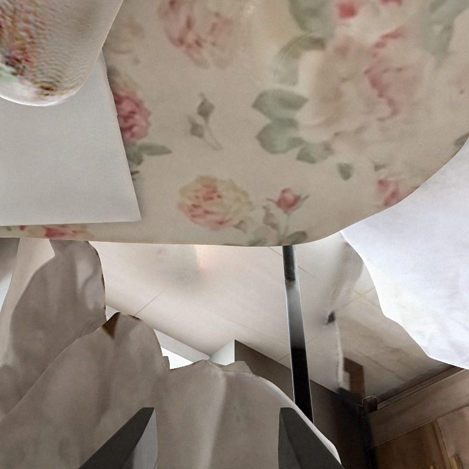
does the long black bar @ (x=299, y=386) fall within 100 cm of gripper tips
Yes.
How much space is there between your fingertips and the spot at pixel (x=116, y=138)?
~29.0 cm.
Say how far the tool tip is from the spot at pixel (x=309, y=137).
~28.7 cm.
Along the gripper's pointing direction, how far is the fingertip plane from the spot at pixel (x=195, y=372)?
~24.6 cm.
My fingers vs the spot at pixel (x=195, y=372): how far apart, left to right?
2.6 cm to the left.
